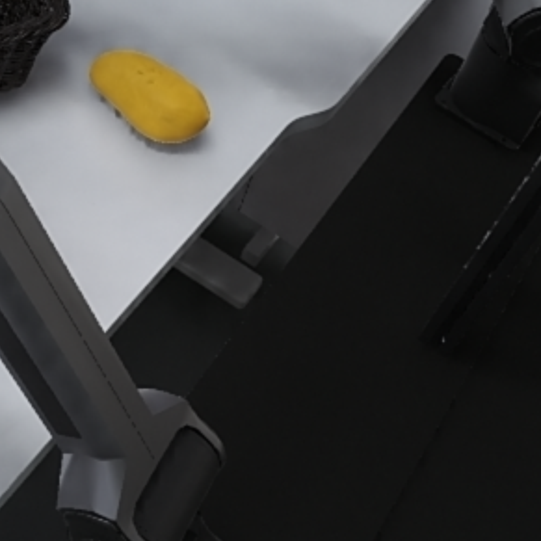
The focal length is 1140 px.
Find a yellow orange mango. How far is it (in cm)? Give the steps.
Location: (175, 101)
Opposite edges: (109, 52), (194, 137)
Apparent size = sqrt((194 - 109)**2 + (137 - 52)**2) = 120 px
Actual size ~ 11.1 cm
Depth = focal length * actual size / apparent size = 1140 * 11.1 / 120 = 105.5 cm
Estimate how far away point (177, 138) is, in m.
1.024
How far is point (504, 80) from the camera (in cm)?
107.2
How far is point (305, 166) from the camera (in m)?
1.781
